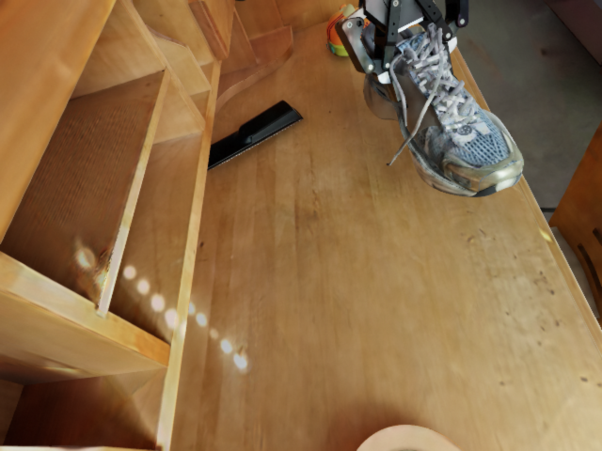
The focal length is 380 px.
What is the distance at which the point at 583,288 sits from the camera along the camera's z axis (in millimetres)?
583

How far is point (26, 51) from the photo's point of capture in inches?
6.25

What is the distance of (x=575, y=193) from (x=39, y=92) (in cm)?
70.2

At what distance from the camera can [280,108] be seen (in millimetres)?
652

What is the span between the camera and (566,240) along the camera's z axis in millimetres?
627

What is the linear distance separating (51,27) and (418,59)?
324mm

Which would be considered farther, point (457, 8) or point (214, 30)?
point (214, 30)

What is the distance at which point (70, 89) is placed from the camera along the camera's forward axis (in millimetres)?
169

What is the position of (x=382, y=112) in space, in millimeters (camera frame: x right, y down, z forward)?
(103, -143, 483)

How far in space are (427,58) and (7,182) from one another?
0.370 m

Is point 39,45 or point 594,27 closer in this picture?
point 39,45

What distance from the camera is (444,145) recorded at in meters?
0.384

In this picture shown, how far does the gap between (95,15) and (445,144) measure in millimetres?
314

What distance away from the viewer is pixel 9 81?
147 mm

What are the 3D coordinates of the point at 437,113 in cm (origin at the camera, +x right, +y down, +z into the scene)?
(13.6, -11.2, 38.0)

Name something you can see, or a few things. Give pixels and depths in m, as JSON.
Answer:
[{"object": "black bar", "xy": [271, 124], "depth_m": 0.639}, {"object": "blue grey sneaker", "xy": [483, 163], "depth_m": 0.355}]

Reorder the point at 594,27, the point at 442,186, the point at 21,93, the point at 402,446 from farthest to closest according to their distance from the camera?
1. the point at 594,27
2. the point at 442,186
3. the point at 402,446
4. the point at 21,93

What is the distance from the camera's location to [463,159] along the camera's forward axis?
0.367 meters
